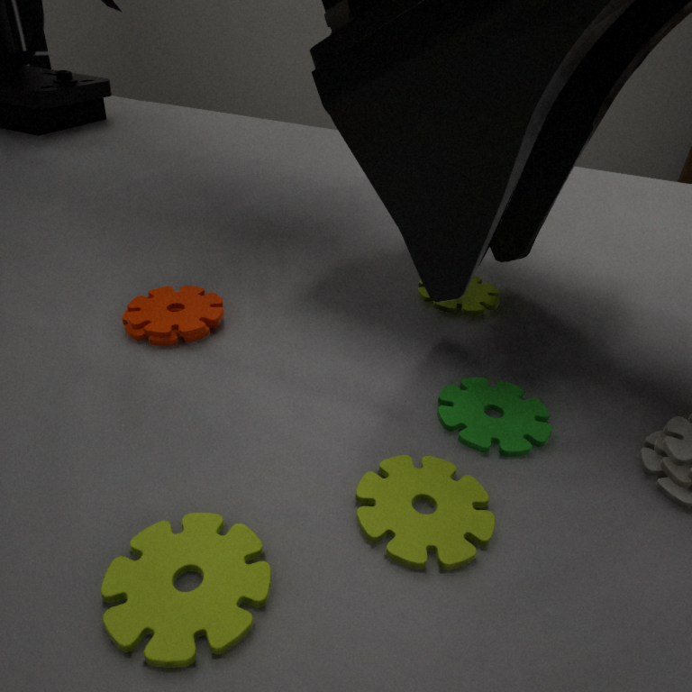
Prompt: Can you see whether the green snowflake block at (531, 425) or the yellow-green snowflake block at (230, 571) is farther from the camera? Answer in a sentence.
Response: Of the green snowflake block at (531, 425) and the yellow-green snowflake block at (230, 571), the more remote from the camera is the green snowflake block.

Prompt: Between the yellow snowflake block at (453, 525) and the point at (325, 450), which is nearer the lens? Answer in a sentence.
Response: Of the point at (325, 450) and the yellow snowflake block at (453, 525), the shallower in depth is the yellow snowflake block at (453, 525).

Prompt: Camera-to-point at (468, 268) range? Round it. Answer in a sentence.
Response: The distance from the camera to the point at (468, 268) is 18 cm.

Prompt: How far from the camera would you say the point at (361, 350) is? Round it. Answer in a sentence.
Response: The depth of the point at (361, 350) is 19 cm.

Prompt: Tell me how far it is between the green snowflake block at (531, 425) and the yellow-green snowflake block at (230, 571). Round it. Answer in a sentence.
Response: The straight-line distance between the green snowflake block at (531, 425) and the yellow-green snowflake block at (230, 571) is 9 cm.

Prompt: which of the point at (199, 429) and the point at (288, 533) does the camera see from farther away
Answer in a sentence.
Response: Depth comparison of the point at (199, 429) and the point at (288, 533): the farther is the point at (199, 429).

